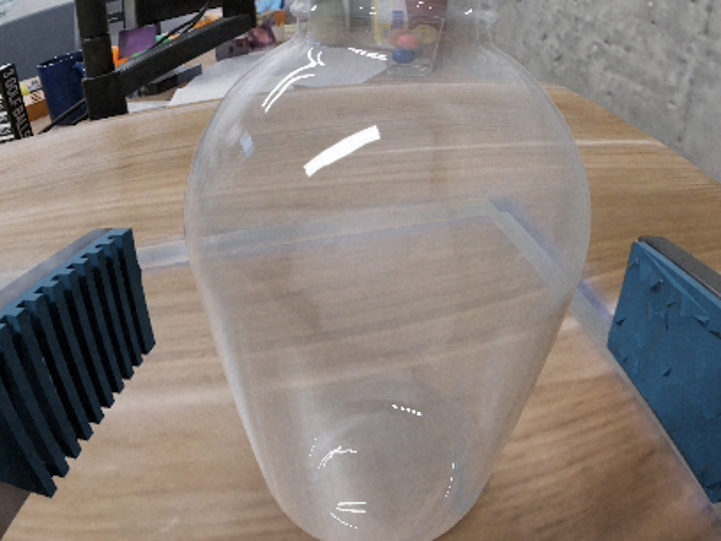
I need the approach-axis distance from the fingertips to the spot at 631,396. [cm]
Around 4.7 cm
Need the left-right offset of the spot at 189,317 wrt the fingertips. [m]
0.077 m to the left
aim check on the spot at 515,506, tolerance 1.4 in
No
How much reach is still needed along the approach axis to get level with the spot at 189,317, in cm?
Around 8.4 cm
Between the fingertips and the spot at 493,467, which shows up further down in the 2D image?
The spot at 493,467
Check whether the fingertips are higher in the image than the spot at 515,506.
Yes
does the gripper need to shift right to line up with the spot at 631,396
Yes
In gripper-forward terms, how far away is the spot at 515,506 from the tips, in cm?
Around 1.1 cm
